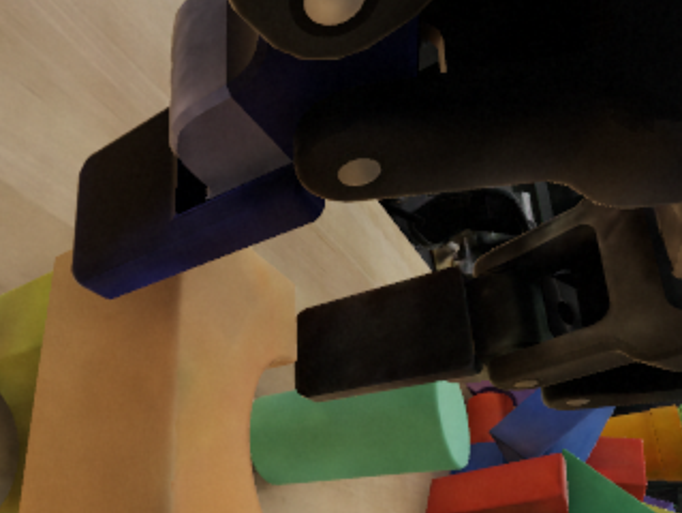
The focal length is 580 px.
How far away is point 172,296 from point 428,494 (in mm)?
354

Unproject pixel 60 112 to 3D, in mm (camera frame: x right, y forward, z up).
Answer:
(-89, 180, 45)

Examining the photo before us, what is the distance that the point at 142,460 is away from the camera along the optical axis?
0.254 feet

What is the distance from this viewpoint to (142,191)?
7.7 cm

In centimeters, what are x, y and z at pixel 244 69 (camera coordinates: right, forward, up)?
(-0.9, 5.5, 1.6)

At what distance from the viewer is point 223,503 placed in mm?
83

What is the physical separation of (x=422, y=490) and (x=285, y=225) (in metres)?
0.360

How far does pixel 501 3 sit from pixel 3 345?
4.25 inches

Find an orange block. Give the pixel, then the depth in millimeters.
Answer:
(172, 471), 75 millimeters

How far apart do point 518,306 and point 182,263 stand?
7.0 centimetres

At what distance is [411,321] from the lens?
0.418ft

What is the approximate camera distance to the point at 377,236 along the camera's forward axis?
1.450 feet

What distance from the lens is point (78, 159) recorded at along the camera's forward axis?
0.180 meters

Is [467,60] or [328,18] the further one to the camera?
[467,60]

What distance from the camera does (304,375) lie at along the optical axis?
0.132 m

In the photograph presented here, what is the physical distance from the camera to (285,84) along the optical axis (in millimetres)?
57
